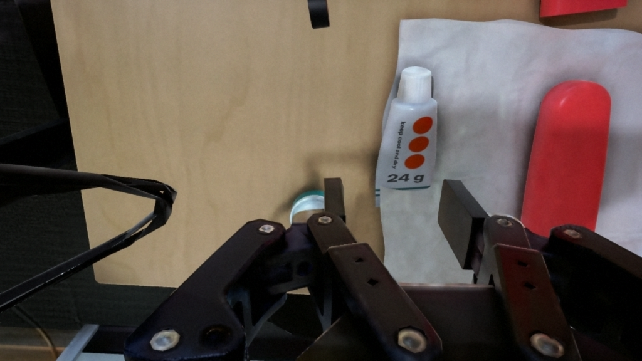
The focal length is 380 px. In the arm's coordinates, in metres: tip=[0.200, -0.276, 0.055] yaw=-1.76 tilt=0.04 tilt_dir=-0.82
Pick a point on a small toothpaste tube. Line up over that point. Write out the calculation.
Small toothpaste tube: at (412, 121)
Where the gripper would land: (367, 149)
Gap right in the picture ≈ 0.021 m
Gap up in the picture ≈ 0.022 m
Picture right, in the arm's axes = (cos(yaw), sin(yaw)) = (cos(-1.76), sin(-1.76)) = (-0.188, -0.982)
Picture up, in the arm's axes = (-sin(yaw), cos(yaw)) = (0.982, -0.188)
Move = gap right × picture right + gap up × picture up = 0.021 × (-0.188, -0.982) + 0.022 × (0.982, -0.188) = (0.018, -0.025) m
Target = tip + move = (0.200, -0.276) + (0.018, -0.025) = (0.218, -0.301) m
Length of the move = √(0.018² + (-0.025)²) = 0.031 m
Lined up to begin with (within 0.02 m)? 0.031 ≥ 0.02, so no
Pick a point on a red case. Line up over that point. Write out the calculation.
Red case: at (574, 161)
Where the gripper would land: (367, 149)
Gap right in the picture ≈ 0.118 m
Gap up in the picture ≈ 0.000 m
Picture right, in the arm's axes = (cos(yaw), sin(yaw)) = (cos(-1.76), sin(-1.76)) = (-0.188, -0.982)
Picture up, in the arm's axes = (-sin(yaw), cos(yaw)) = (0.982, -0.188)
Move = gap right × picture right + gap up × picture up = 0.118 × (-0.188, -0.982) + 0.000 × (0.982, -0.188) = (-0.022, -0.116) m
Target = tip + move = (0.200, -0.276) + (-0.022, -0.116) = (0.178, -0.392) m
Length of the move = √((-0.022)² + (-0.116)²) = 0.118 m
Lined up to begin with (within 0.02 m)? 0.118 ≥ 0.02, so no
